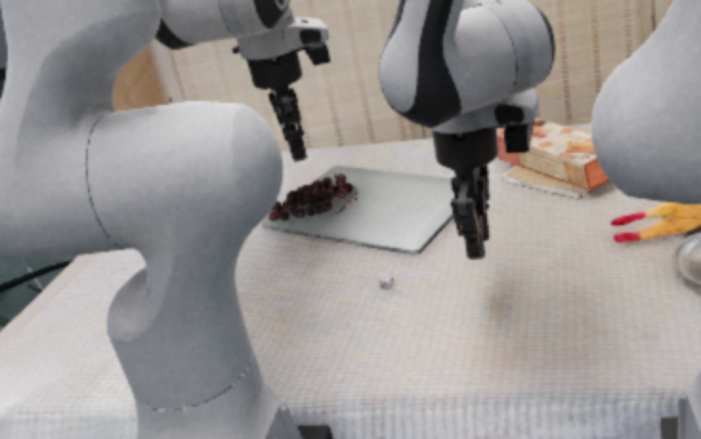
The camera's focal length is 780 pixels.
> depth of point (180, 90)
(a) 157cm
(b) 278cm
(a) 157cm
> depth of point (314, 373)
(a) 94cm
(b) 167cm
(a) 94cm
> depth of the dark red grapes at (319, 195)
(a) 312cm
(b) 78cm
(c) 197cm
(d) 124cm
(d) 124cm
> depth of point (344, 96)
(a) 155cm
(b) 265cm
(a) 155cm
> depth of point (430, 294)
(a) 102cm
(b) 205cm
(a) 102cm
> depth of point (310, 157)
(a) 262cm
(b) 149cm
(b) 149cm
